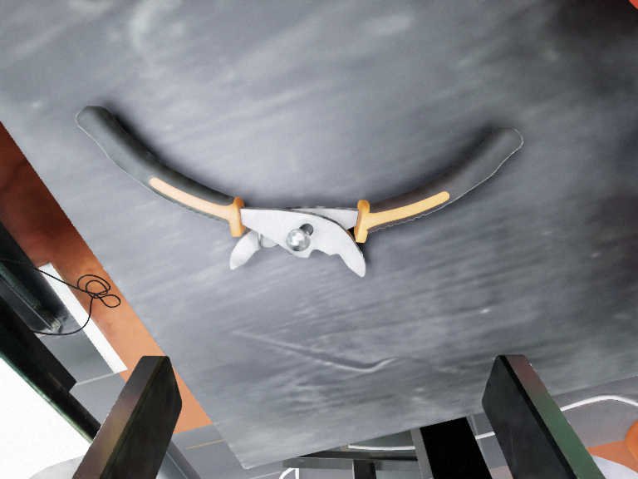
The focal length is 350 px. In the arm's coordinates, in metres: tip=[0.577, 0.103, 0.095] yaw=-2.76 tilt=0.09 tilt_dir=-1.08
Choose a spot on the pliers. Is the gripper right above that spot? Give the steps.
Pliers: at (266, 224)
Going straight down, the gripper lands at: (327, 243)
Gap right in the picture: about -0.031 m
Gap up in the picture: about 0.010 m
Picture right, in the arm's axes = (cos(yaw), sin(yaw)) = (cos(-2.76), sin(-2.76)) = (-0.928, -0.372)
Picture up, in the arm's axes = (-sin(yaw), cos(yaw)) = (0.372, -0.928)
Move = gap right * picture right + gap up * picture up = -0.031 * (-0.928, -0.372) + 0.010 * (0.372, -0.928) = (0.032, 0.002) m
Goal = tip + move = (0.577, 0.103) + (0.032, 0.002) = (0.609, 0.105) m
Distance to move = sqrt(0.032^2 + 0.002^2) = 0.032 m
Lined up (within 0.02 m)? 0.032 >= 0.02, so no
